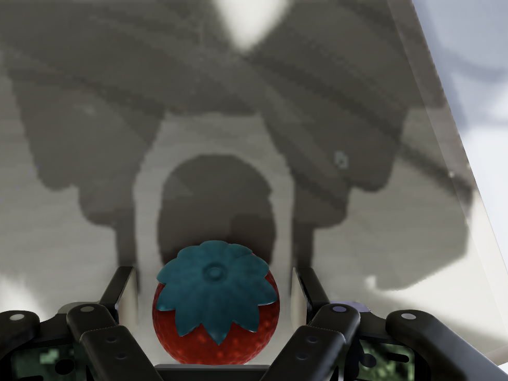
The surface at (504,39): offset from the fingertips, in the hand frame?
The surface at (504,39) is 127 mm to the right, 96 mm up and 52 mm forward.
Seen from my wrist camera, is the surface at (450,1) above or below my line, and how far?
That's 111 mm up, gripper frame.
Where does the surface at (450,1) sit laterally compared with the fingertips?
102 mm to the right, approximately.
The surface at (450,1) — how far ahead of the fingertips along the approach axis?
About 52 mm, forward only.
